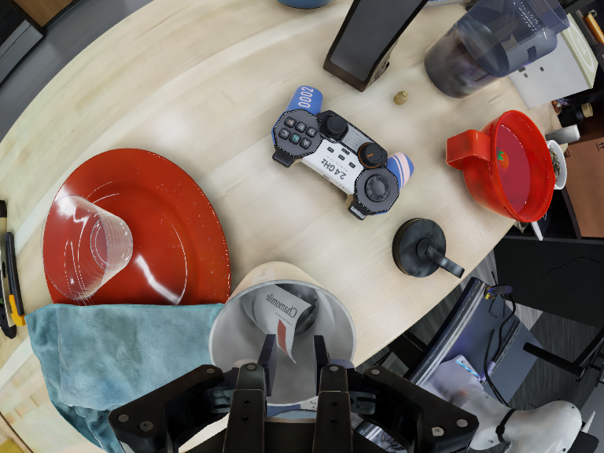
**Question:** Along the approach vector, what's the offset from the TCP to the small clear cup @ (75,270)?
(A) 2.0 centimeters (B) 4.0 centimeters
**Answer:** (B) 4.0 centimeters

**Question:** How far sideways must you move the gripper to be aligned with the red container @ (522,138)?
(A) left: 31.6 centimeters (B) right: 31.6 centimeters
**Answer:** (B) right: 31.6 centimeters

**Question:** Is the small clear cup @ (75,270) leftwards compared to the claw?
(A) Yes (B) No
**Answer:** (A) Yes

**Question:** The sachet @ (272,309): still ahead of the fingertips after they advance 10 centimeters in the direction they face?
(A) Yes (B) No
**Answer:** (B) No

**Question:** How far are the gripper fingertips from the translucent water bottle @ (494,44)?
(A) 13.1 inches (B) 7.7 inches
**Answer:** (A) 13.1 inches

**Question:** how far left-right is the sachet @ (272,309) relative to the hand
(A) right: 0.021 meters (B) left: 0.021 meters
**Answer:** (B) left: 0.021 meters

